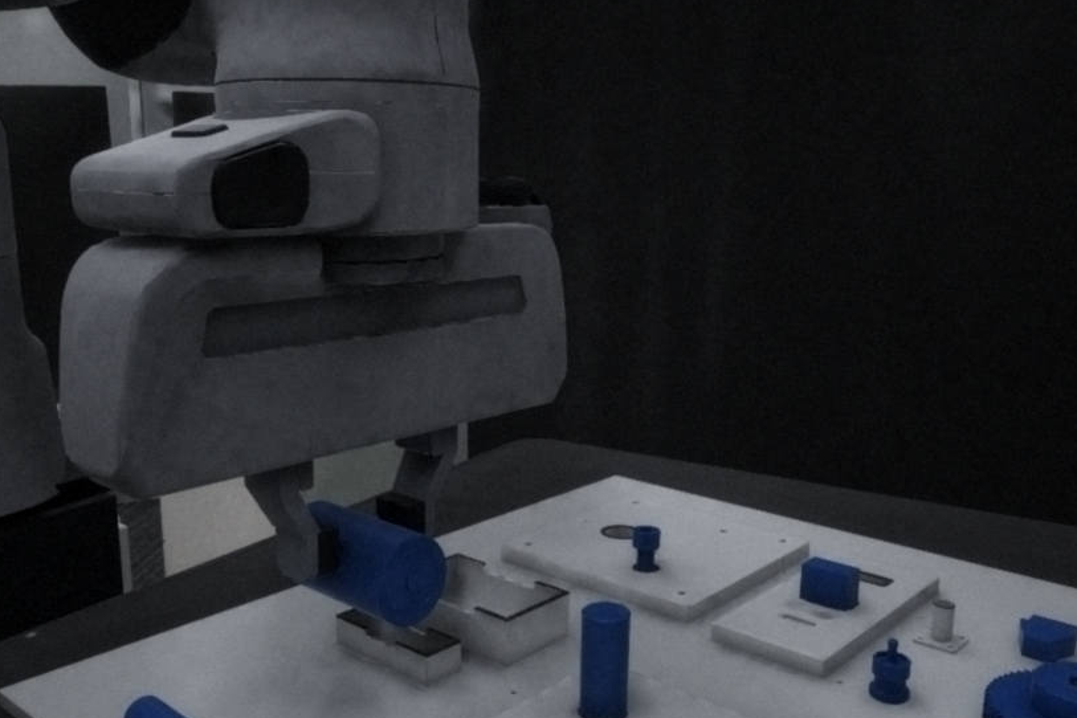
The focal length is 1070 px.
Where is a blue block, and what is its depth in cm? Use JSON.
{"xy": [1052, 639], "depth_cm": 42.6}
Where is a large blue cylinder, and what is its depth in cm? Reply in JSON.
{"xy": [376, 580], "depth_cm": 36.7}
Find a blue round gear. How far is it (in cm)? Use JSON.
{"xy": [1045, 712], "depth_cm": 36.3}
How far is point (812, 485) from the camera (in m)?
0.68
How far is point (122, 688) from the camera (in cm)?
40.2
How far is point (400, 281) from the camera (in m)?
0.35
